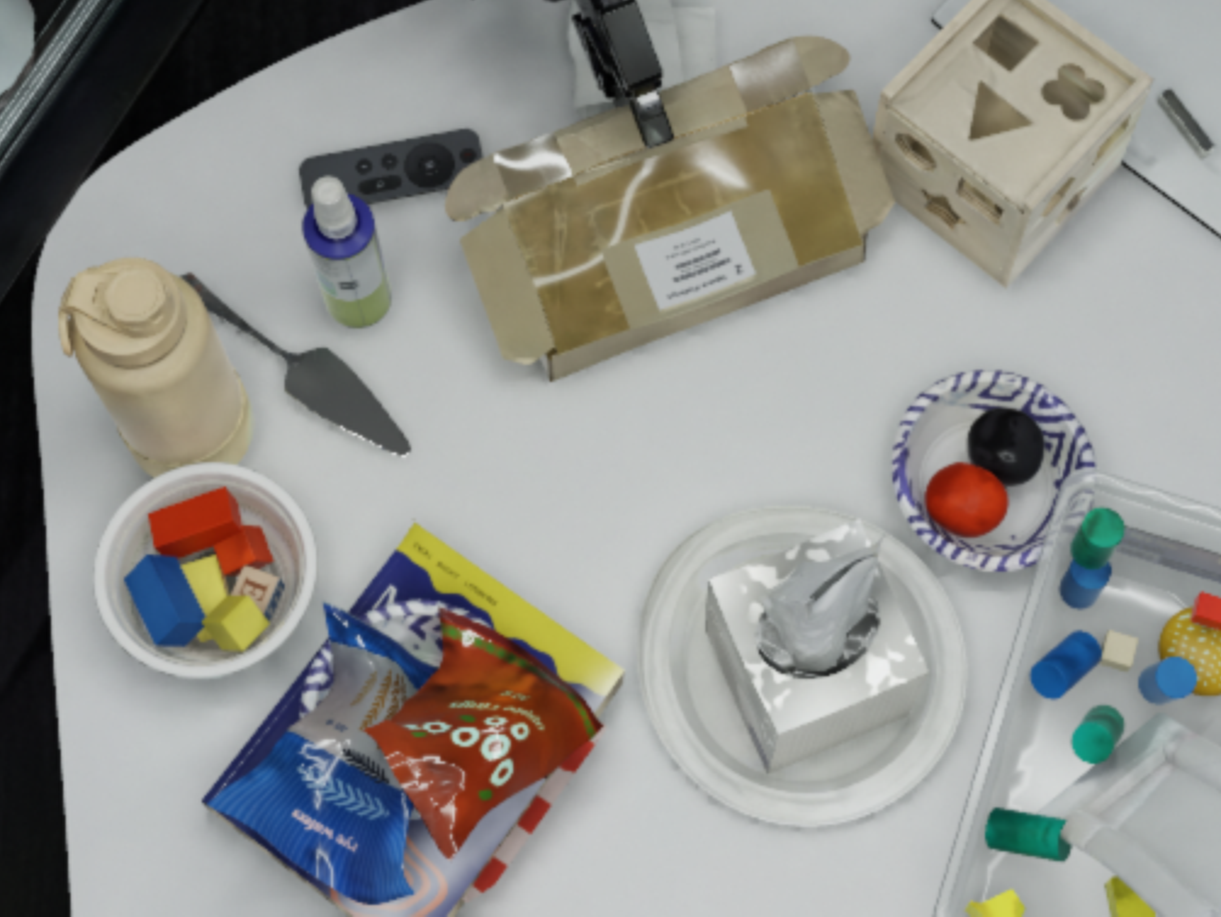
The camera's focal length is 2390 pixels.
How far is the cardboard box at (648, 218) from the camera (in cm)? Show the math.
Physical size ≈ 31.3 cm
Edge pixels: (477, 285), (868, 133)
Size in the image = √((868 - 477)² + (285 - 133)²) = 420 px
Depth = focal length × physical size / size in the image = 2390 × 31.3 / 420 = 178.1 cm
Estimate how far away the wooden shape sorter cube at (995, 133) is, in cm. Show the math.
Physical size ≈ 19.5 cm
Edge pixels: (917, 218), (1090, 31)
Size in the image = √((1090 - 917)² + (218 - 31)²) = 255 px
Depth = focal length × physical size / size in the image = 2390 × 19.5 / 255 = 182.8 cm
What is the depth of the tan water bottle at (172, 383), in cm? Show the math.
Physical size ≈ 8.9 cm
Edge pixels: (109, 414), (228, 356)
Size in the image = √((228 - 109)² + (414 - 356)²) = 132 px
Depth = focal length × physical size / size in the image = 2390 × 8.9 / 132 = 161.1 cm
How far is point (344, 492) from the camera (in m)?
1.751
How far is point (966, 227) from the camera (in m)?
1.783
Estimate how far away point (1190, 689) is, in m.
1.642
